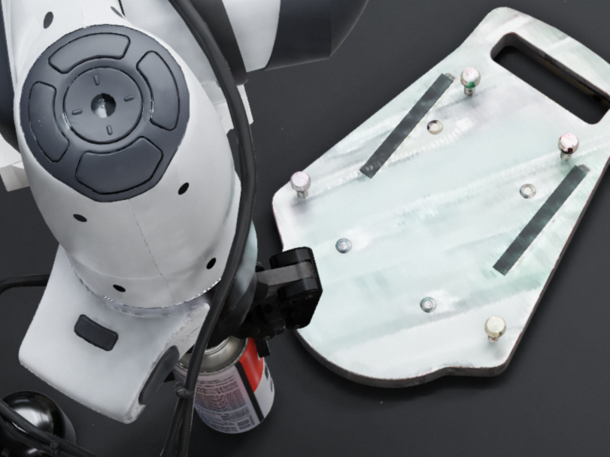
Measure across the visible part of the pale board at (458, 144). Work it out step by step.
Actual size: about 28.6 cm
Edges: (342, 376), (525, 13)
Size in the image = sqrt((525 - 342)^2 + (376 - 13)^2) = 407 px
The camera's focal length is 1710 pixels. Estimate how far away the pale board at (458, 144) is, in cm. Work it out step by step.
Distance from the camera = focal length * actual size / size in the image = 1710 * 28.6 / 407 = 120.2 cm
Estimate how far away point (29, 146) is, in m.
0.684
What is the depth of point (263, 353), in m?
0.995
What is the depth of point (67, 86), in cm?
68.4
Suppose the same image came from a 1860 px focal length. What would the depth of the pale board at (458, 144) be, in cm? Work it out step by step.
Distance from the camera = focal length * actual size / size in the image = 1860 * 28.6 / 407 = 130.7 cm
